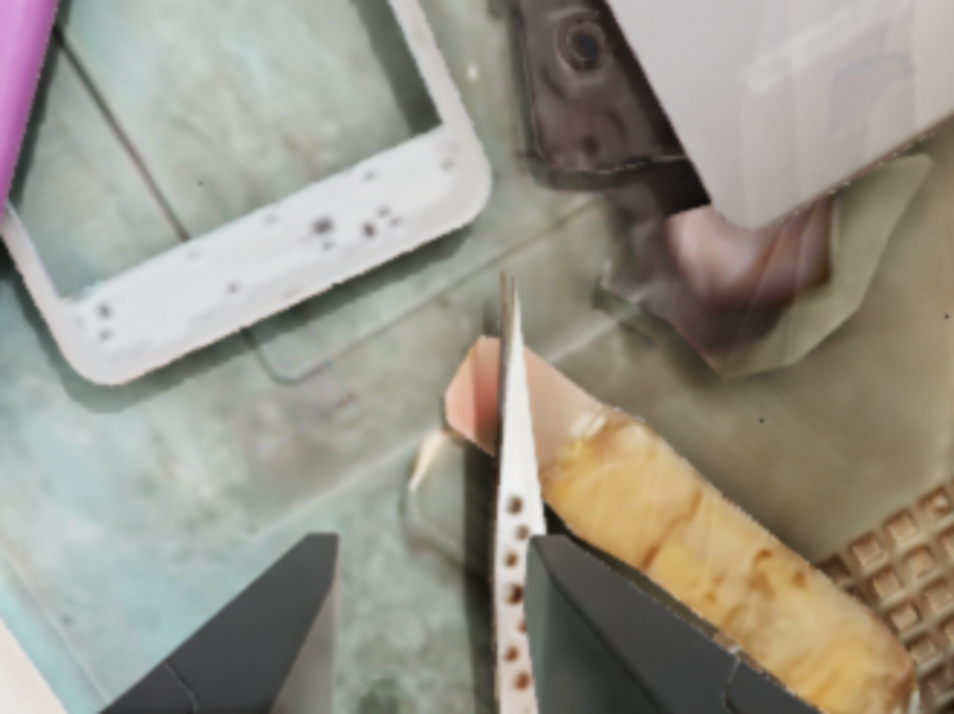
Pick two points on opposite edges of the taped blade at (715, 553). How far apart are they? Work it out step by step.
Physical span ≈ 1.9 cm
Opposite edges: (682, 600), (745, 513)
Span in the image = √((745 − 682)² + (600 − 513)²) = 107 px
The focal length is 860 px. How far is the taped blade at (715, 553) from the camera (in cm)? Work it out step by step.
Depth = focal length × physical span ÷ span in the image = 860 × 1.9 ÷ 107 = 15.3 cm
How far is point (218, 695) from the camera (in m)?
0.066
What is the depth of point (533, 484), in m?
0.140
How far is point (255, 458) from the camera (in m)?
0.148
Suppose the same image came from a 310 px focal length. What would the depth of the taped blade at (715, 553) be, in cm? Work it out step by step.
Depth = focal length × physical span ÷ span in the image = 310 × 1.9 ÷ 107 = 5.5 cm
